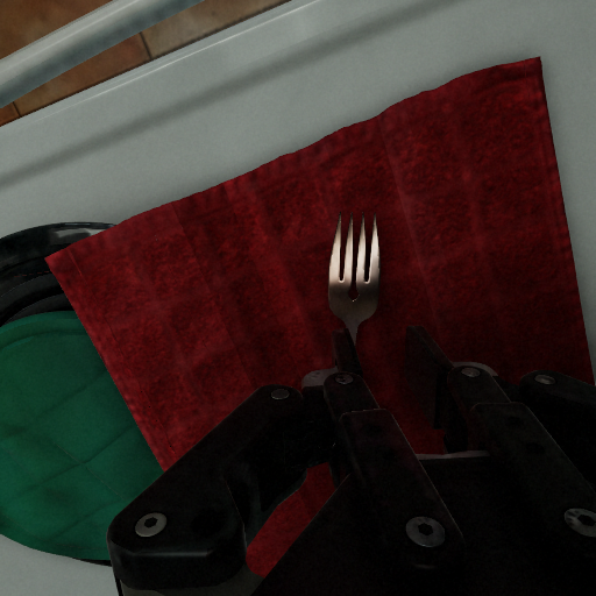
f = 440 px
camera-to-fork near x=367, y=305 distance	8.9 in.
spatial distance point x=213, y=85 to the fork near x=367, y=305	5.1 in.
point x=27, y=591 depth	12.9 in.
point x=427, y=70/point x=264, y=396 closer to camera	Point x=264, y=396.
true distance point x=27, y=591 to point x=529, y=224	16.5 in.
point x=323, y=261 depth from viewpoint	9.2 in.
